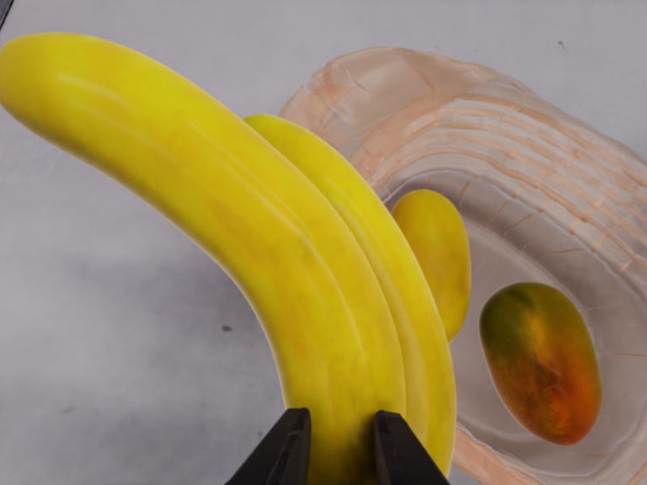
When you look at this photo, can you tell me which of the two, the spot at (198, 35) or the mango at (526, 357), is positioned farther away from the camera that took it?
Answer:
spot at (198, 35)
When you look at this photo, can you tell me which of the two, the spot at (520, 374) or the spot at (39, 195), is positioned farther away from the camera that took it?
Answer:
spot at (39, 195)
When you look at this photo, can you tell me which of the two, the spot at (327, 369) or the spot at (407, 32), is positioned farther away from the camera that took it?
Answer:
spot at (407, 32)
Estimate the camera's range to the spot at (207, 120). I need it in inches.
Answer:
4.7
